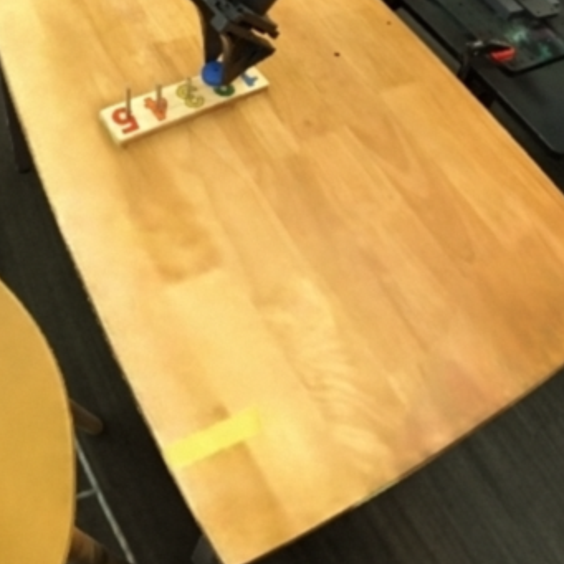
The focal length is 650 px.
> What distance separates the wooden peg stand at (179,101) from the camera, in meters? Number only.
0.764
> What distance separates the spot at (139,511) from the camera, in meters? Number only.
1.261
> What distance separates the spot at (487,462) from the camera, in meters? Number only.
1.431
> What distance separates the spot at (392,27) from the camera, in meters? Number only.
0.936
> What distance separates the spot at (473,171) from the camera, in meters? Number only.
0.805
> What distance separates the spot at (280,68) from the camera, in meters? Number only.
0.842
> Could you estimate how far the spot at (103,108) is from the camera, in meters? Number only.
0.754
